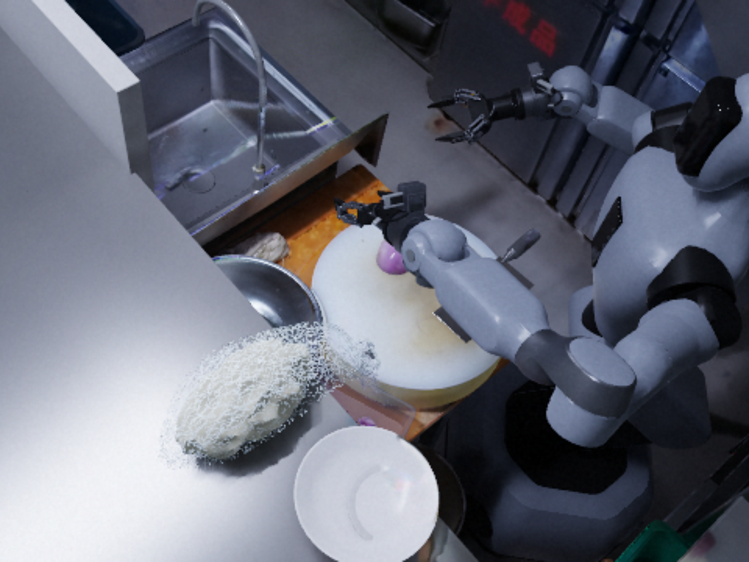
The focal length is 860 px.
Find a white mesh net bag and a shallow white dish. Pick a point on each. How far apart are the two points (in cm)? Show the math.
White mesh net bag: at (272, 381), depth: about 116.6 cm
Shallow white dish: at (386, 494), depth: about 118.9 cm
Gap in the image plane: about 22.1 cm
Depth gap = 118.9 - 116.6 = 2.3 cm
Straight-line distance = sqrt(gap in the image plane^2 + depth gap^2) = sqrt(22.1^2 + 2.3^2) = 22.2 cm
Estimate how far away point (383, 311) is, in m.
1.74
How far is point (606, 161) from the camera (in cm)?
263.5
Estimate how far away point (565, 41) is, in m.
2.45
